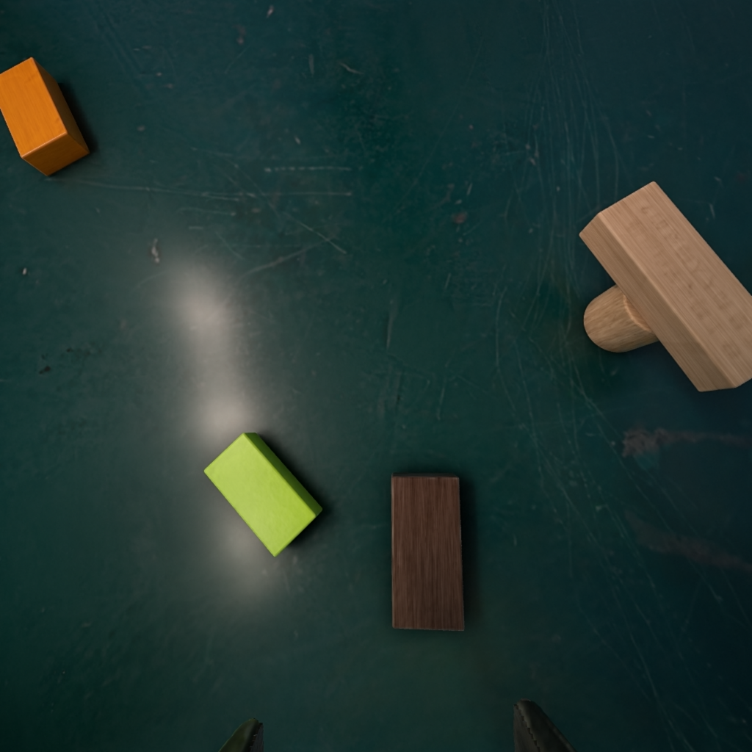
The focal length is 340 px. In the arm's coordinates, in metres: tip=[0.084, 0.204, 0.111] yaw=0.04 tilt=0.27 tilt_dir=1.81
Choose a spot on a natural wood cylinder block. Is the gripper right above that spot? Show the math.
Natural wood cylinder block: pixel (613, 307)
Where the gripper would land: (391, 577)
Offset right in the image: about 0.096 m
Offset up in the image: about 0.111 m
Image right, in the arm's axes = (cos(yaw), sin(yaw)) = (cos(0.04), sin(0.04)) = (0.999, 0.040)
Image up, in the arm's axes = (-sin(yaw), cos(yaw)) = (-0.040, 0.999)
Move = offset right * image right + offset up * image up = 0.096 * (0.999, 0.040) + 0.111 * (-0.040, 0.999) = (0.091, 0.115) m
Target = tip + move = (0.084, 0.204) + (0.091, 0.115) = (0.175, 0.319) m
Length of the move = sqrt(0.091^2 + 0.115^2) = 0.147 m
Lined up (within 0.02 m)? 0.147 >= 0.02, so no
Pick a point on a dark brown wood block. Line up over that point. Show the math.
Dark brown wood block: pixel (415, 593)
Where the gripper would land: (391, 577)
Offset right in the image: about 0.010 m
Offset up in the image: about 0.001 m
Image right, in the arm's axes = (cos(yaw), sin(yaw)) = (cos(0.04), sin(0.04)) = (0.999, 0.040)
Image up, in the arm's axes = (-sin(yaw), cos(yaw)) = (-0.040, 0.999)
Move = offset right * image right + offset up * image up = 0.010 * (0.999, 0.040) + 0.001 * (-0.040, 0.999) = (0.010, 0.001) m
Target = tip + move = (0.084, 0.204) + (0.010, 0.001) = (0.094, 0.205) m
Length of the move = sqrt(0.010^2 + 0.001^2) = 0.010 m
Already lined up (within 0.02 m)? 0.010 < 0.02, so yes
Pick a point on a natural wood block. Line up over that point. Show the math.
Natural wood block: pixel (692, 300)
Where the gripper would land: (391, 577)
Offset right in the image: about 0.107 m
Offset up in the image: about 0.106 m
Image right, in the arm's axes = (cos(yaw), sin(yaw)) = (cos(0.04), sin(0.04)) = (0.999, 0.040)
Image up, in the arm's axes = (-sin(yaw), cos(yaw)) = (-0.040, 0.999)
Move = offset right * image right + offset up * image up = 0.107 * (0.999, 0.040) + 0.106 * (-0.040, 0.999) = (0.103, 0.110) m
Target = tip + move = (0.084, 0.204) + (0.103, 0.110) = (0.187, 0.314) m
Length of the move = sqrt(0.103^2 + 0.110^2) = 0.151 m
Already lined up (within 0.02 m)? 0.151 >= 0.02, so no
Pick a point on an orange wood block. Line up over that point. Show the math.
Orange wood block: pixel (25, 98)
Where the gripper would land: (391, 577)
Offset right in the image: about -0.190 m
Offset up in the image: about 0.251 m
Image right, in the arm's axes = (cos(yaw), sin(yaw)) = (cos(0.04), sin(0.04)) = (0.999, 0.040)
Image up, in the arm's axes = (-sin(yaw), cos(yaw)) = (-0.040, 0.999)
Move = offset right * image right + offset up * image up = -0.190 * (0.999, 0.040) + 0.251 * (-0.040, 0.999) = (-0.200, 0.243) m
Target = tip + move = (0.084, 0.204) + (-0.200, 0.243) = (-0.116, 0.447) m
Length of the move = sqrt((-0.200)^2 + 0.243^2) = 0.315 m
Already lined up (within 0.02 m)? 0.315 >= 0.02, so no
